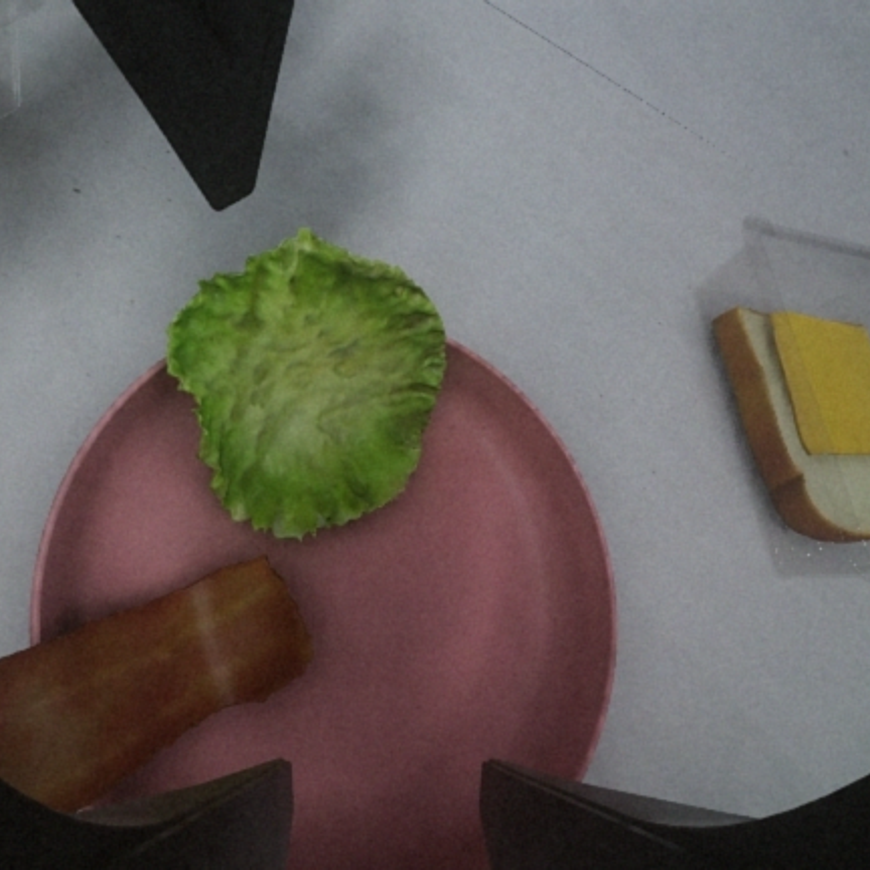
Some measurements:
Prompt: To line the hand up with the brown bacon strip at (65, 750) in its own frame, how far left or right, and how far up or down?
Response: Left 8.2 cm / down 3.1 cm

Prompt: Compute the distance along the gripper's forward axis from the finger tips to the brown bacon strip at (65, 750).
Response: About 3.7 cm

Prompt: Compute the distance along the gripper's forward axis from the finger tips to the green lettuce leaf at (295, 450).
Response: About 13.7 cm

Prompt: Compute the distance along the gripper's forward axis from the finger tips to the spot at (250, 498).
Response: About 12.1 cm

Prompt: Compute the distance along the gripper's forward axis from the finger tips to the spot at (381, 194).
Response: About 24.9 cm

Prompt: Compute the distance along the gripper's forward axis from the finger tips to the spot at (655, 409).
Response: About 22.9 cm

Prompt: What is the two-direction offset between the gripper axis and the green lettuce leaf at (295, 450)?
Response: Left 3.3 cm / up 1.6 cm

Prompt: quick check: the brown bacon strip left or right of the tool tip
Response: Left

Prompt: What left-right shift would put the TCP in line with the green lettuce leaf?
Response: Left 3.3 cm

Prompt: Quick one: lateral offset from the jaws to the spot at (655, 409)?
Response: Right 15.4 cm

